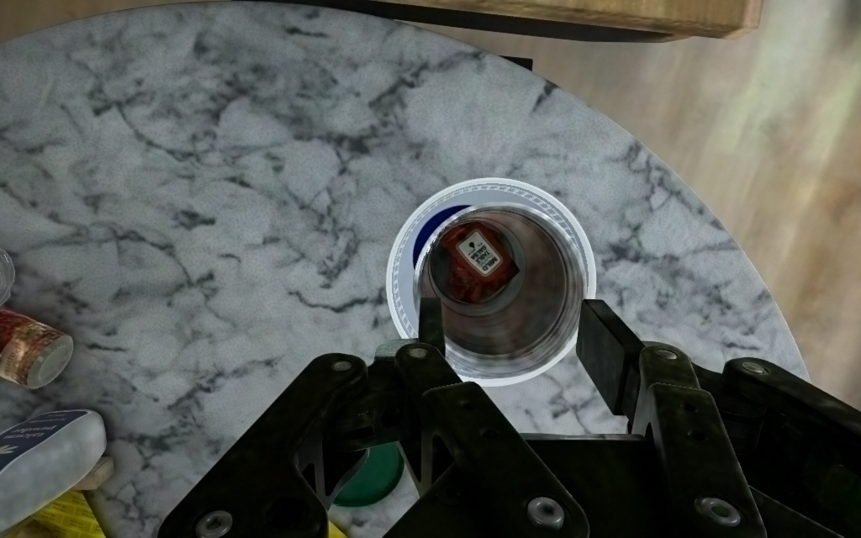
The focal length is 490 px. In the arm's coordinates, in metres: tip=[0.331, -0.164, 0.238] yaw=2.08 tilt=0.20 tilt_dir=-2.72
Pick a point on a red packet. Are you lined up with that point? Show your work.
Red packet: pixel (500, 270)
Spot straight below the gripper: (453, 255)
Error right in the picture ≈ 0.036 m
Error up in the picture ≈ -0.010 m
Picture right, in the arm's axes = (cos(yaw), sin(yaw)) = (cos(2.08), sin(2.08)) = (-0.487, 0.873)
Picture up, in the arm's axes = (-sin(yaw), cos(yaw)) = (-0.873, -0.487)
Move = error right × picture right + error up × picture up = 0.036 × (-0.487, 0.873) + (-0.010) × (-0.873, -0.487) = (-0.009, 0.036) m
New position = tip + move = (0.331, -0.164) + (-0.009, 0.036) = (0.322, -0.128) m
Distance to move = √((-0.009)² + 0.036²) = 0.037 m
Lined up (within 0.02 m)? 0.037 ≥ 0.02, so no
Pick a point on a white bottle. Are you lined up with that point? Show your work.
White bottle: pixel (39, 445)
Spot straight below the gripper: (453, 255)
Error right in the picture ≈ -0.291 m
Error up in the picture ≈ -0.134 m
Picture right, in the arm's axes = (cos(yaw), sin(yaw)) = (cos(2.08), sin(2.08)) = (-0.487, 0.873)
Picture up, in the arm's axes = (-sin(yaw), cos(yaw)) = (-0.873, -0.487)
Move = error right × picture right + error up × picture up = -0.291 × (-0.487, 0.873) + (-0.134) × (-0.873, -0.487) = (0.259, -0.189) m
New position = tip + move = (0.331, -0.164) + (0.259, -0.189) = (0.590, -0.353) m
Distance to move = √(0.259² + (-0.189)²) = 0.321 m
Lined up (within 0.02 m)? 0.321 ≥ 0.02, so no
